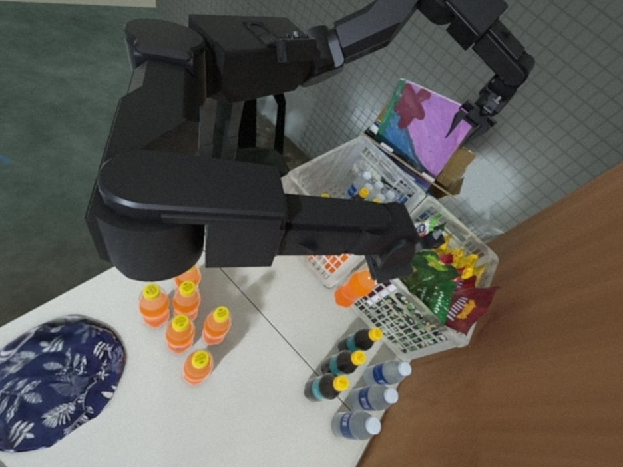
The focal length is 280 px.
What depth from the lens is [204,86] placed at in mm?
538

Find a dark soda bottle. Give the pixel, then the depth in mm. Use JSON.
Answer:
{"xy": [324, 383], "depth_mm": 613}

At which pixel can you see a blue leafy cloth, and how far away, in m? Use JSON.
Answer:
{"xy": [18, 384], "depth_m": 0.546}

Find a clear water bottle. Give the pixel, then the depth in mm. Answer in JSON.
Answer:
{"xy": [359, 400], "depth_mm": 689}

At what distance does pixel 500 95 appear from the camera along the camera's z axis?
0.74 metres

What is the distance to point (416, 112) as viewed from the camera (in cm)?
105.3

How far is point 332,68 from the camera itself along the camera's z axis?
72.8 cm

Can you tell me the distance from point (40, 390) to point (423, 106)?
130.4 cm

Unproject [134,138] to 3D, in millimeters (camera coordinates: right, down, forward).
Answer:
(-194, -105, 319)

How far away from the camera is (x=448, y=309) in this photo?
692 mm

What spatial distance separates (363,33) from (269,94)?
28.4cm

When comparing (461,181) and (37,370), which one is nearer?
(37,370)

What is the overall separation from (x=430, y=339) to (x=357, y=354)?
248 mm

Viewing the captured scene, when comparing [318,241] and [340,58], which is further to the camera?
[340,58]

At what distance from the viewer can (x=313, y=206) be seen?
34.1cm

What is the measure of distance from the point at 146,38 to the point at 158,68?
0.211ft

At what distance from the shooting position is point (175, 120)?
36.2 cm

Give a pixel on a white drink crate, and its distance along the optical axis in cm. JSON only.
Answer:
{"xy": [345, 165], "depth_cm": 109.3}

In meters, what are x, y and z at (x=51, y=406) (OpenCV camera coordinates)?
(-0.477, 0.320, 0.545)

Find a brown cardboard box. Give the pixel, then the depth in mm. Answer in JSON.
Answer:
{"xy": [454, 172], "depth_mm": 1119}

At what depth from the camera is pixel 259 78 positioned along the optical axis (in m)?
0.61

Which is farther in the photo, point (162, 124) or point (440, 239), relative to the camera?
point (440, 239)
